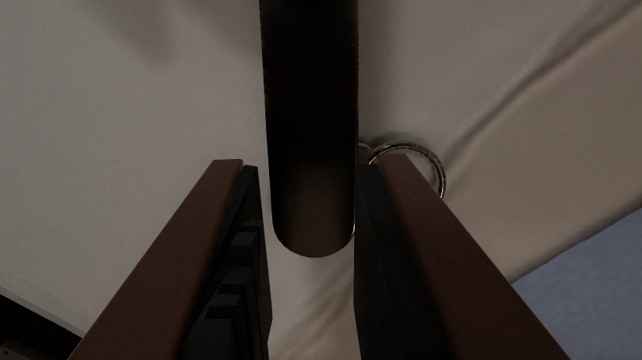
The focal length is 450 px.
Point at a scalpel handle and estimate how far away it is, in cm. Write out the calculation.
Location: (309, 135)
Opposite edges: (262, 77), (358, 77)
Span in pixels = 358 − 262 = 96 px
Actual span ≈ 1.2 cm
Depth = focal length × actual span / span in pixels = 450 × 1.2 / 96 = 5.6 cm
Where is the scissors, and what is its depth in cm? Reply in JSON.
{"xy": [363, 151], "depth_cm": 11.3}
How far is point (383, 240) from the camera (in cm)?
4.3
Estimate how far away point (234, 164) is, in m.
0.060
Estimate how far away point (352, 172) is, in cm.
6.3
